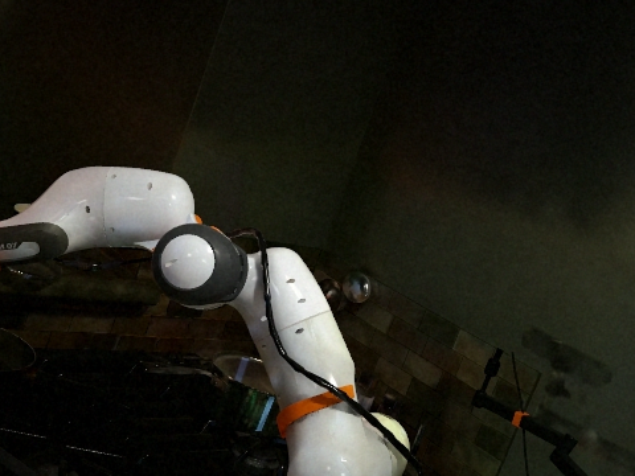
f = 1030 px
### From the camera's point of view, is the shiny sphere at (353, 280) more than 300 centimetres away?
No

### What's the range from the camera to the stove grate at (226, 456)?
172 centimetres

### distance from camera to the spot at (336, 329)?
135 centimetres

